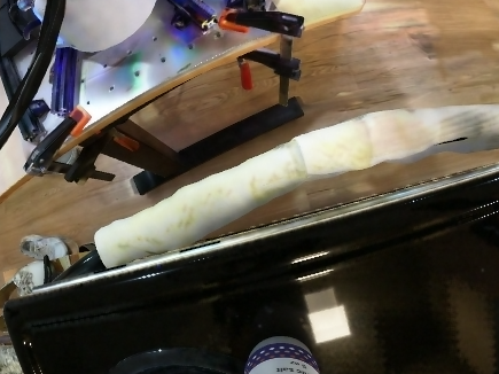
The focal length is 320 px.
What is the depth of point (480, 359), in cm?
20.2
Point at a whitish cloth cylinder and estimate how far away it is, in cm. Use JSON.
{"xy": [351, 152], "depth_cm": 25.3}
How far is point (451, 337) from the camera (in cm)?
20.3
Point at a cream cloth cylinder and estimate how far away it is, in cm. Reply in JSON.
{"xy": [160, 221], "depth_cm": 26.1}
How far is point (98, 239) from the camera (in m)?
0.263
